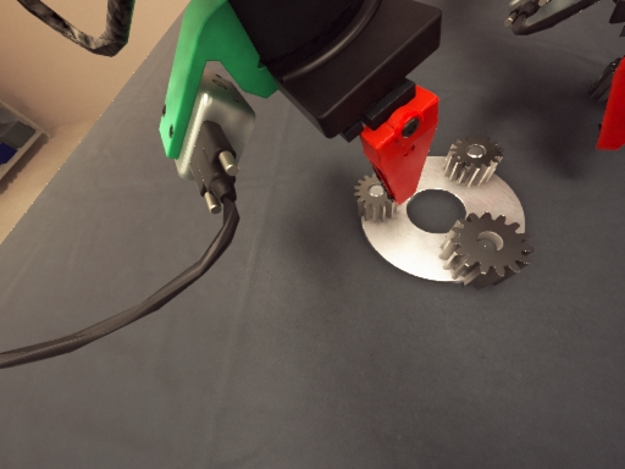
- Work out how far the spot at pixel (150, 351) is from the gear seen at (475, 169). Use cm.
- 34.6 centimeters.
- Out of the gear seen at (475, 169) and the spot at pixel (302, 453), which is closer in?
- The spot at pixel (302, 453).
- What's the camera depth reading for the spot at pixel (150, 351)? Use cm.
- 22.4 centimeters.
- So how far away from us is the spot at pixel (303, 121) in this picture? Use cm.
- 33.6 centimeters.
